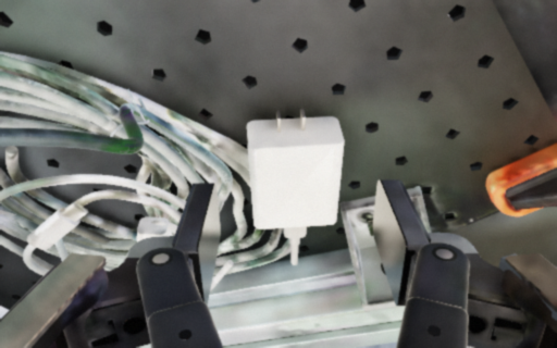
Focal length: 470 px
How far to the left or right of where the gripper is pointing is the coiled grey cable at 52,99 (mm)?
Left: 87 millimeters
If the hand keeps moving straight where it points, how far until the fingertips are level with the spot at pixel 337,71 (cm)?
About 4.1 centimeters
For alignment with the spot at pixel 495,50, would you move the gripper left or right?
Right
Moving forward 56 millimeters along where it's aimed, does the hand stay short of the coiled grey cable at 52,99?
Nope
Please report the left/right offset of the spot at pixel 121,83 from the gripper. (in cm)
Left: 6.9 centimeters
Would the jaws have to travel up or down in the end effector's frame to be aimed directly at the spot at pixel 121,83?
Up
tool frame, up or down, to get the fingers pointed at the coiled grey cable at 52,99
Up
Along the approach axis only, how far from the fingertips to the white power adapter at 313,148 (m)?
About 0.028 meters
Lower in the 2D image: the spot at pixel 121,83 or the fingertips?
The fingertips
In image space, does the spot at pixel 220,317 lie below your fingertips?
Yep
